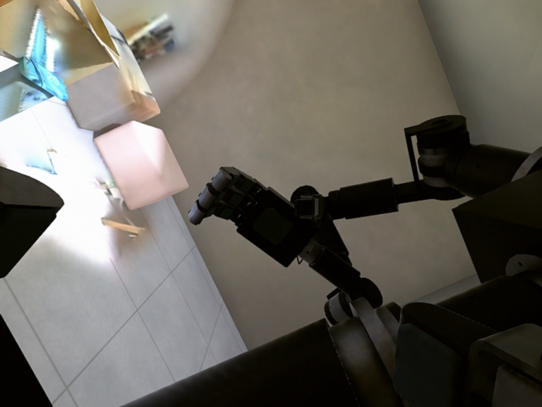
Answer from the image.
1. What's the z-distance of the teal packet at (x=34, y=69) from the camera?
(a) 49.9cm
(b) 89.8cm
(b)
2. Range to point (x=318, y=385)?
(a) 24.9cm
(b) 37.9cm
(a)
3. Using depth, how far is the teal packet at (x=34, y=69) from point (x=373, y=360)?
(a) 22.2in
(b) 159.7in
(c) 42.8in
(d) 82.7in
(c)
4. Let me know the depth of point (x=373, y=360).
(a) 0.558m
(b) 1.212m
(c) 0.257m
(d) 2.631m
(c)
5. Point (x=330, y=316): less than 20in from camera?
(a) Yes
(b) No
(b)
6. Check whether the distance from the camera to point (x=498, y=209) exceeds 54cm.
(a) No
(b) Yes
(a)
